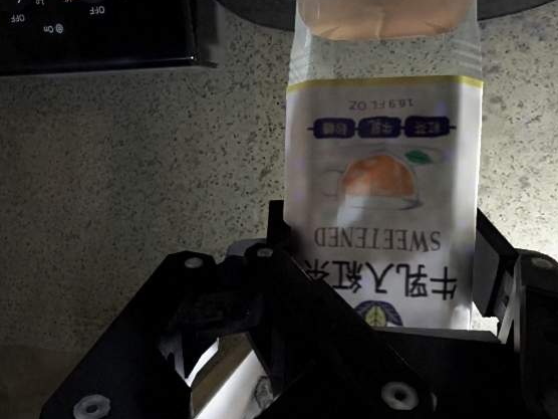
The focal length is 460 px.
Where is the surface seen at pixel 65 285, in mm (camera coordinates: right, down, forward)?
(-237, 85, 501)

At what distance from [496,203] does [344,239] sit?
0.31 metres

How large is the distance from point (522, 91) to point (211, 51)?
0.26 metres

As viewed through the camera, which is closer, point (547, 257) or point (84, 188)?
point (547, 257)

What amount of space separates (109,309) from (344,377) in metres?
0.46

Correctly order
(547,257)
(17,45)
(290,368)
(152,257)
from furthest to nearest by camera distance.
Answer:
(152,257) → (17,45) → (547,257) → (290,368)

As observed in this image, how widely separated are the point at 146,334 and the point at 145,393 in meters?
0.01

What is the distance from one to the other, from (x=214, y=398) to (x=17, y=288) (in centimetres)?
31.7

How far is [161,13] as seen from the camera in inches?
12.89

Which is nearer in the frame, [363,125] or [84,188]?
[363,125]

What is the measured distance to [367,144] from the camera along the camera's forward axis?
13.1 centimetres

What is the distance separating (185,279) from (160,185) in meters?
0.37

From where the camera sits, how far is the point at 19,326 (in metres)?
0.52

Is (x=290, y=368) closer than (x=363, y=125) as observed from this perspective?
Yes

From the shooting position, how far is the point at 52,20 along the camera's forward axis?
34.9cm

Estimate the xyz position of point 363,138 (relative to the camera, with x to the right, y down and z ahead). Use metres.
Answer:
(0.024, -0.020, 0.131)

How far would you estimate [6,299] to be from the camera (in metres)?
0.52

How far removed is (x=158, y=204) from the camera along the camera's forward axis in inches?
18.41

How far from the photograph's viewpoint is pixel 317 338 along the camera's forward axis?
85mm

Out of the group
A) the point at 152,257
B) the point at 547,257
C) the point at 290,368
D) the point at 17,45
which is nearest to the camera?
the point at 290,368

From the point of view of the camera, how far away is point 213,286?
0.12 m

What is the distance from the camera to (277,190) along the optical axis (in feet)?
1.43

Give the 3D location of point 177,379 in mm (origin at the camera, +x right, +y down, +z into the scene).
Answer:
(-18, 30, 79)
